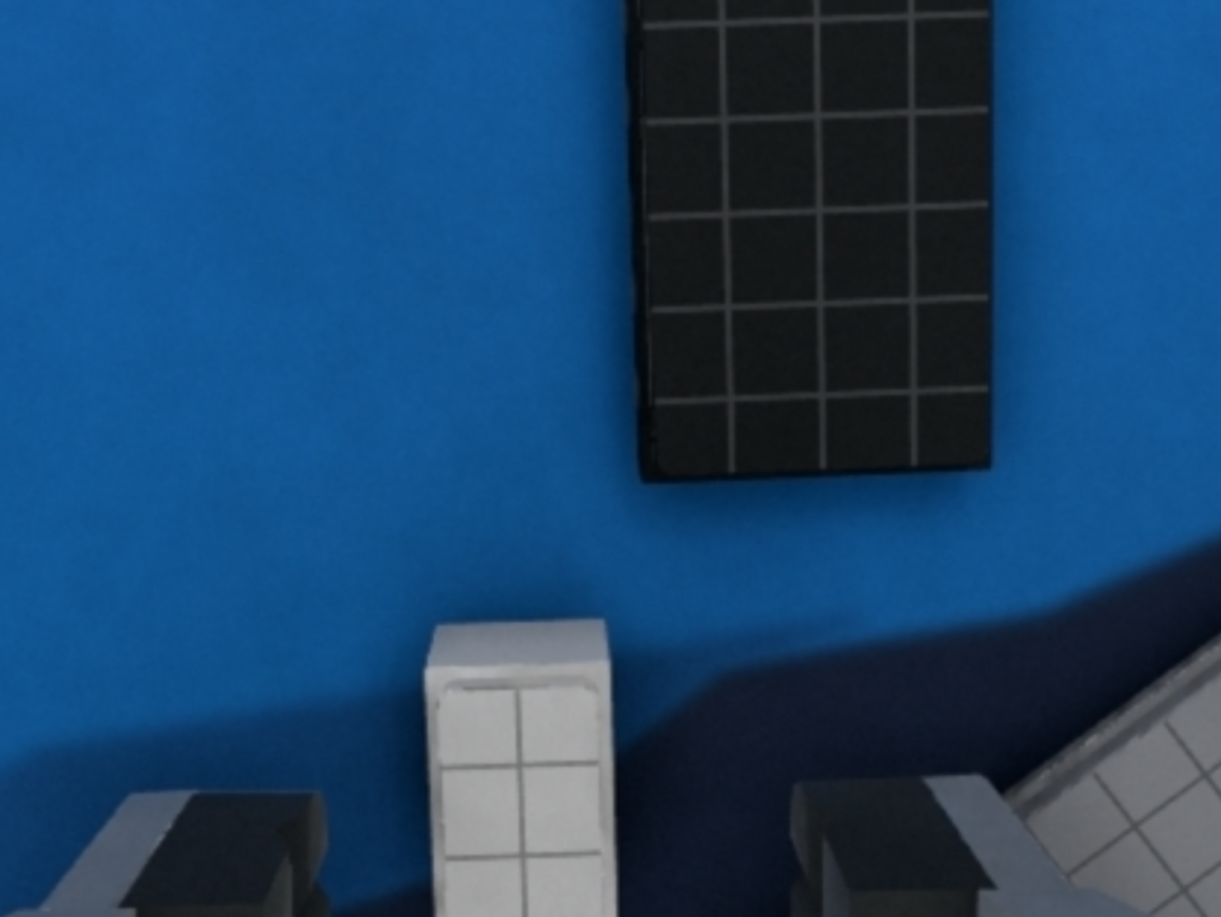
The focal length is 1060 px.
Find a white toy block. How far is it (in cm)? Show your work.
Position in the image: (514, 868)
Endpoints: (431, 778), (613, 772)
Span in the image = sqrt((613 - 431)^2 + (778 - 772)^2) = 182 px
Actual span: about 1.6 cm
Distance = focal length * actual span / span in the image = 1060 * 1.6 / 182 = 9.3 cm
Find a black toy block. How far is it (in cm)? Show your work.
Position in the image: (806, 287)
Endpoints: (625, 112), (993, 100)
Span in the image = sqrt((993 - 625)^2 + (112 - 100)^2) = 368 px
Actual span: about 3.1 cm
Distance = focal length * actual span / span in the image = 1060 * 3.1 / 368 = 8.9 cm
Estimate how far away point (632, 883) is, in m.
0.103
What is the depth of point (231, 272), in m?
0.096
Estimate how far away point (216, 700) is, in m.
0.100
